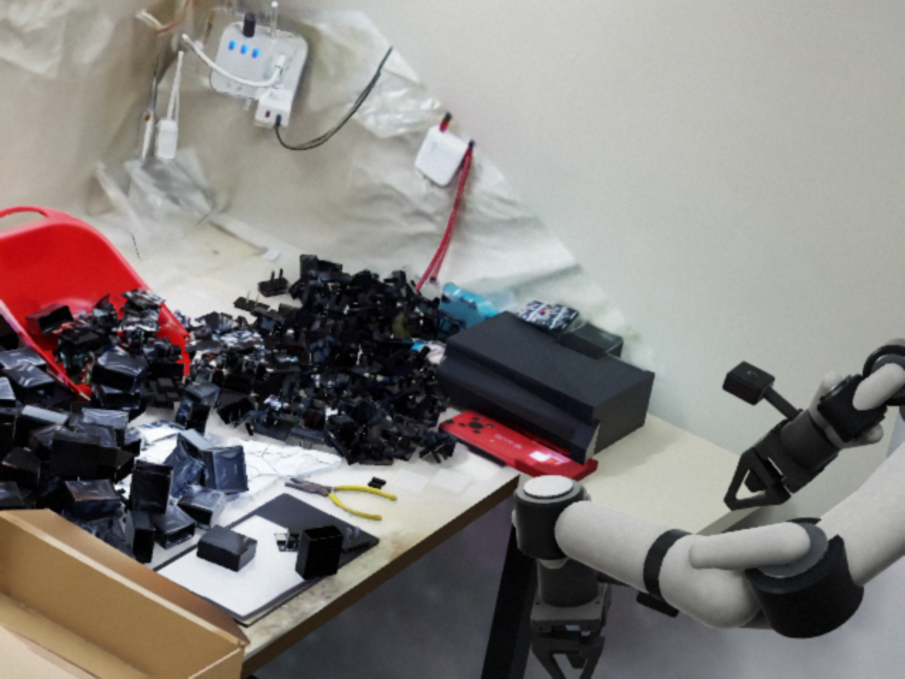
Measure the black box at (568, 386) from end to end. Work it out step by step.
Real span ≈ 25.6 cm
Endpoints: (451, 336), (644, 420)
Span in pixels = √((644 − 451)² + (420 − 336)²) = 210 px
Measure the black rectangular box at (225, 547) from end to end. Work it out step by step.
Real span ≈ 6.4 cm
Endpoints: (199, 537), (253, 558)
Span in pixels = √((253 − 199)² + (558 − 537)²) = 58 px
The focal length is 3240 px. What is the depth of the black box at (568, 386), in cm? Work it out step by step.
Depth = focal length × real span ÷ span in pixels = 3240 × 25.6 ÷ 210 = 395.0 cm
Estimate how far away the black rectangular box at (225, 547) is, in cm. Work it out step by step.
Depth = focal length × real span ÷ span in pixels = 3240 × 6.4 ÷ 58 = 357.5 cm
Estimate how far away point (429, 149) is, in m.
4.048
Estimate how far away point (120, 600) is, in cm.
328.0
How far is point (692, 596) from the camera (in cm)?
275.7
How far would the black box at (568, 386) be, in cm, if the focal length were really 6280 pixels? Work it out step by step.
Depth = focal length × real span ÷ span in pixels = 6280 × 25.6 ÷ 210 = 765.6 cm
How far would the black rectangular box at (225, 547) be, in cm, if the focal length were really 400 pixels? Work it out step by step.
Depth = focal length × real span ÷ span in pixels = 400 × 6.4 ÷ 58 = 44.1 cm
